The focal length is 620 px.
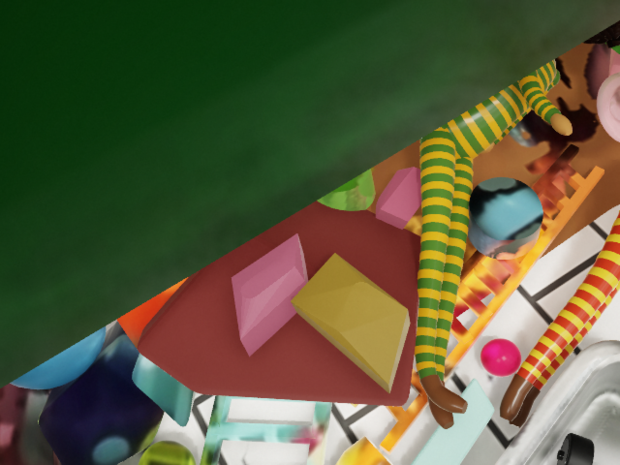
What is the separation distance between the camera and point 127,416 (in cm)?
32.8

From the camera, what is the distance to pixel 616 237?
332 millimetres

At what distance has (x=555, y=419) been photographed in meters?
0.297

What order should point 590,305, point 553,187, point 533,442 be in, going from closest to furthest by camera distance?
point 533,442 → point 590,305 → point 553,187

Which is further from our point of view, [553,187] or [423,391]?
[553,187]

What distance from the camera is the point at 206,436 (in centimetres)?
33.6

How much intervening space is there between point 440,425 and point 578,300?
9.7cm

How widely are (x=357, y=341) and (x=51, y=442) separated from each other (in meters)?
0.172

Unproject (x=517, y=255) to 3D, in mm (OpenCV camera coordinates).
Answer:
(123, 14, 368)

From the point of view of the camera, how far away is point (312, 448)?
327mm

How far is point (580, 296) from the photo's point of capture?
1.064ft

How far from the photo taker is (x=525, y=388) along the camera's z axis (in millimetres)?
317

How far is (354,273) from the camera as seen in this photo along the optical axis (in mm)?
305

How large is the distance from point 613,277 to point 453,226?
0.088 meters

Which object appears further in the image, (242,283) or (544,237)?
(544,237)

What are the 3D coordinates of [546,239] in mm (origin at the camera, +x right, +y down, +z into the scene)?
(143, 4, 374)

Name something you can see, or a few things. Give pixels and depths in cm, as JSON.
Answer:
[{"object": "magenta ball", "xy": [493, 360], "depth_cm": 33.4}, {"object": "pink block", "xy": [266, 284], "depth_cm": 30.4}, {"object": "orange ladder", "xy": [547, 235], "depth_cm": 37.6}, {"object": "round blue toy", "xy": [513, 231], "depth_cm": 35.4}, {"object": "striped doll", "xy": [563, 328], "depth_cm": 32.0}, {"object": "yellow brick", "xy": [337, 297], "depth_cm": 29.9}]

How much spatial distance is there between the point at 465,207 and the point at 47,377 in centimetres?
24.9
